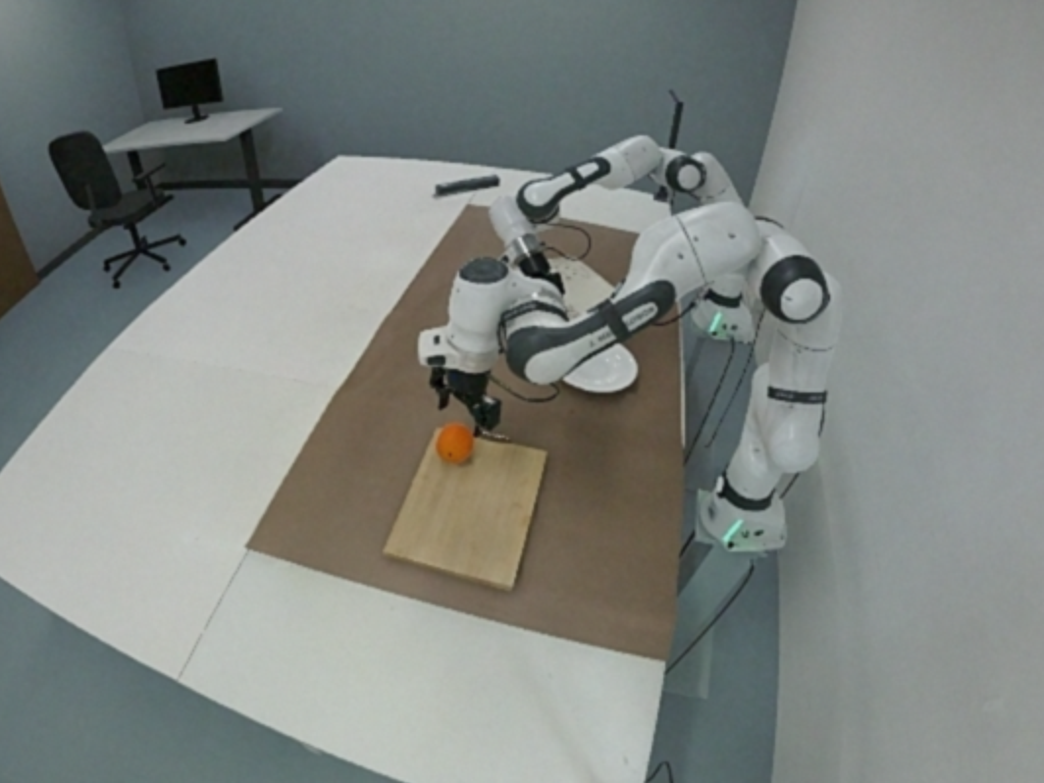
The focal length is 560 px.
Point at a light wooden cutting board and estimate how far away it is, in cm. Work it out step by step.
Pixel: (485, 495)
Edge pixels: (411, 486), (529, 520)
Span in pixels = √((529 - 411)² + (520 - 486)²) = 123 px
True span ≈ 23.7 cm
Depth = focal length · true span / span in pixels = 560 · 23.7 / 123 = 107.9 cm
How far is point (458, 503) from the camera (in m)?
1.053
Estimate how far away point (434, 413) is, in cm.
122.9
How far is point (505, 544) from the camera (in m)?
0.995
